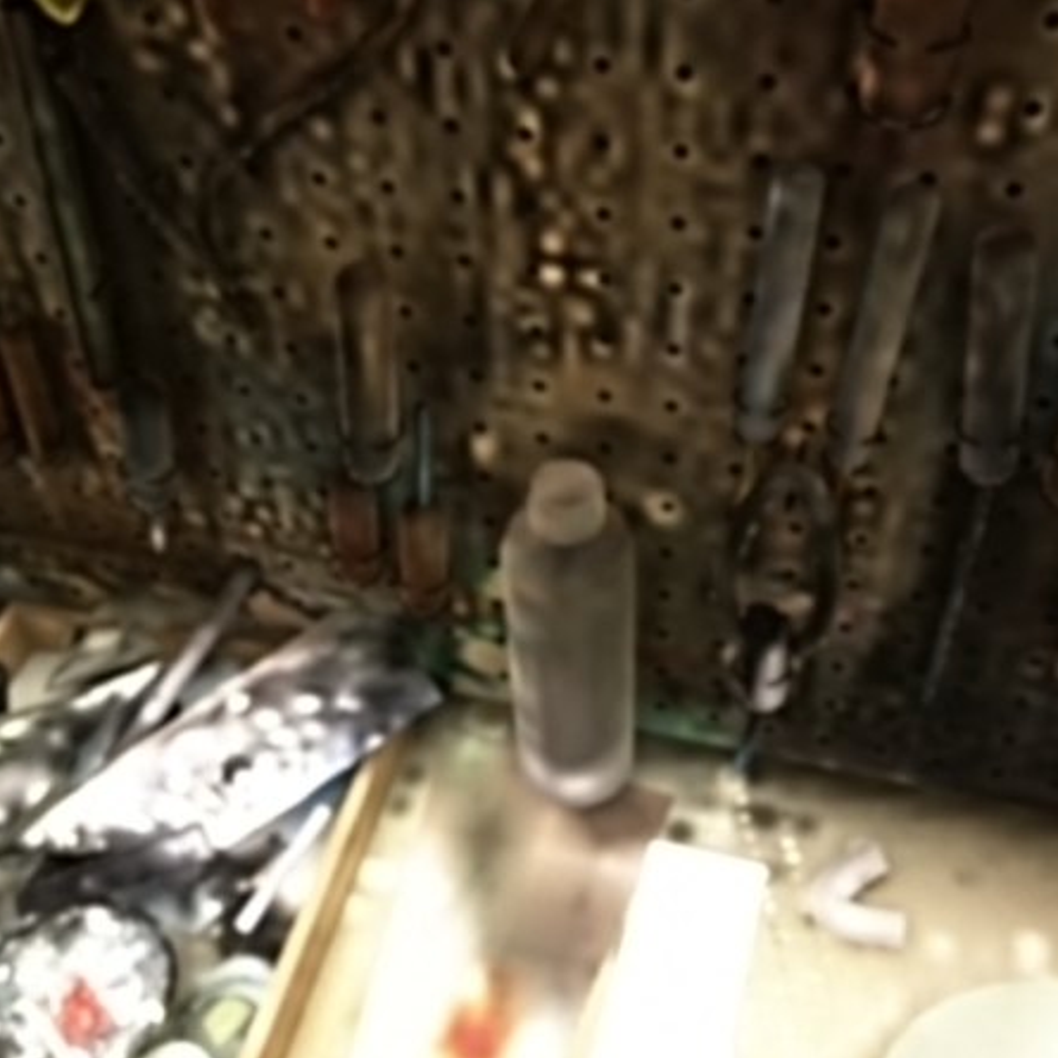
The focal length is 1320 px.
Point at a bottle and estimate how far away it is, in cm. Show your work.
Pixel: (586, 700)
Edges: (511, 653), (632, 653)
Size in pixels = 632 - 511 = 121 px
Physical size ≈ 5.0 cm
Distance = focal length · physical size / size in pixels = 1320 · 5.0 / 121 = 54.5 cm
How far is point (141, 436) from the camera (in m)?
0.536
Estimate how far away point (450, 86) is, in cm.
42.0
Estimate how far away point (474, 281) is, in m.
0.471
